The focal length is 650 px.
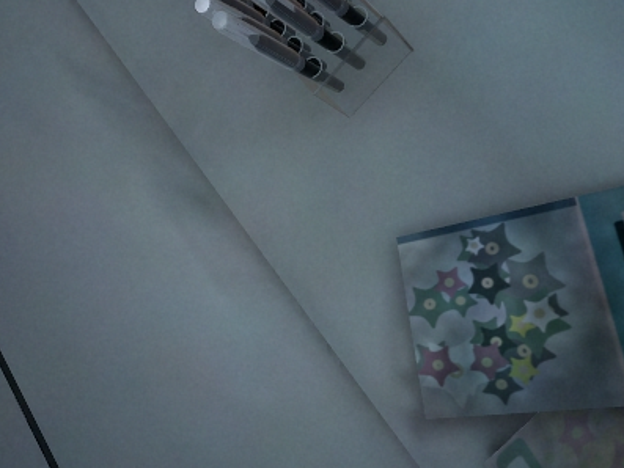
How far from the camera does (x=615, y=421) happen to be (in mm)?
347

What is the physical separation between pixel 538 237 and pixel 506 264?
2.4 centimetres

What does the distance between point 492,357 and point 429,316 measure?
4.4cm

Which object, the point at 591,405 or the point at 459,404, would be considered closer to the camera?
the point at 591,405

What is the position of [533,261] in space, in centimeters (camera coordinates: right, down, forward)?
(12.8, 1.6, 36.8)

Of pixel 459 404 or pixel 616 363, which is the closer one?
pixel 616 363

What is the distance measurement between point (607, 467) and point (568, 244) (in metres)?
0.12

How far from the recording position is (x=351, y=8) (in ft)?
1.21

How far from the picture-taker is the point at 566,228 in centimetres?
36.0

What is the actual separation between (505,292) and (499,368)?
0.142 feet

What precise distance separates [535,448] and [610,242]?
0.403ft

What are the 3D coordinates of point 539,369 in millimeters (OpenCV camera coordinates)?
(128, 76, 360)

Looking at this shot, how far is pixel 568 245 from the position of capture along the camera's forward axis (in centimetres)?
35.9

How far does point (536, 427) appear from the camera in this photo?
1.197ft

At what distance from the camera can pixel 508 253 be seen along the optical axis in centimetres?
37.5

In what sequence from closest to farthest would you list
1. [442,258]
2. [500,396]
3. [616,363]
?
[616,363] → [500,396] → [442,258]

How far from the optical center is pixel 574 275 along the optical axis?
0.36 metres

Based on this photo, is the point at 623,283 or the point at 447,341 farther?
the point at 447,341

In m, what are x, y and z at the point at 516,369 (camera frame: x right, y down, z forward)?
(0.117, 0.077, 0.366)

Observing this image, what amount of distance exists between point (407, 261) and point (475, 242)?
4.4 centimetres

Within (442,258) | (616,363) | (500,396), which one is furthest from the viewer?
(442,258)

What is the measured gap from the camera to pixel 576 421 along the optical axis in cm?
35.6

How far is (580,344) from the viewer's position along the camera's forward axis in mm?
351
